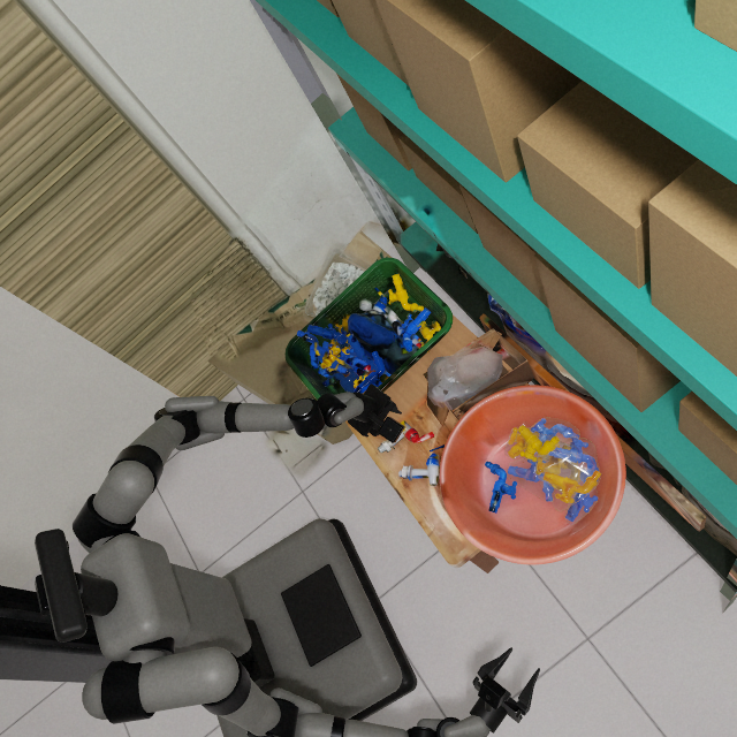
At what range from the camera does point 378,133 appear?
5.309ft

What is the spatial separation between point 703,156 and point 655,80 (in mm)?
61

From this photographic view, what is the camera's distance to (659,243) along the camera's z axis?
0.742 m

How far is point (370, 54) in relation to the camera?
1.209 metres

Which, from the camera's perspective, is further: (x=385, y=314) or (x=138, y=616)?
(x=385, y=314)

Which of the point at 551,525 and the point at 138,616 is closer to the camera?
the point at 138,616

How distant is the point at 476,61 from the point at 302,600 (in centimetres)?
142.7

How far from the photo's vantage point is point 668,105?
19.66 inches

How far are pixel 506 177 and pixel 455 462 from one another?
752 mm

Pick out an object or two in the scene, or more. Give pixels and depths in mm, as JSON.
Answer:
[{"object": "yellow tap", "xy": [536, 442], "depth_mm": 1565}, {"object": "salmon-pink basin", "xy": [487, 435], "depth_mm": 1647}]

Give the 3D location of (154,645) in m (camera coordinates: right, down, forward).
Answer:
(-0.350, 0.454, 1.215)

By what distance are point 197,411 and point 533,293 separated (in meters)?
0.730

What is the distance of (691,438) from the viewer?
3.900 ft

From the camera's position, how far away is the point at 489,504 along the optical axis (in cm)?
161.2

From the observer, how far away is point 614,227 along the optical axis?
82.2cm

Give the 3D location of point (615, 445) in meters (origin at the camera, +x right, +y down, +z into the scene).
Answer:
(0.491, 0.152, 1.476)

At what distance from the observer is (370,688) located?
1743mm

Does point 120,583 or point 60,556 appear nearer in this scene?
point 60,556
